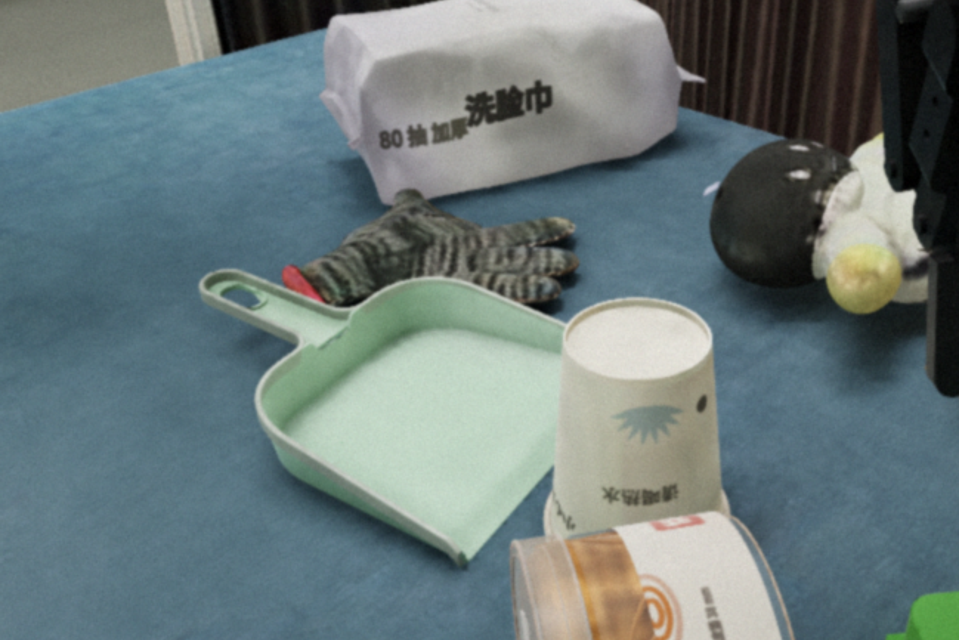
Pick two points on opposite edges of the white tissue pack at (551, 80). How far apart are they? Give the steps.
Physical size ≈ 23.0 cm
Edges: (332, 115), (675, 61)
Apparent size = √((675 − 332)² + (115 − 61)²) = 347 px
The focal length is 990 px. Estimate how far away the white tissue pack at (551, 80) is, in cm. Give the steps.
Distance = focal length × physical size ÷ apparent size = 990 × 23.0 ÷ 347 = 65.6 cm
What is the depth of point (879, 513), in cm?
38.3
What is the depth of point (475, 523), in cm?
38.2
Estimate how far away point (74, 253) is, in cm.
59.2
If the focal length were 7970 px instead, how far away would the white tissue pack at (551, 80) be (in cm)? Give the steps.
Distance = focal length × physical size ÷ apparent size = 7970 × 23.0 ÷ 347 = 528.3 cm
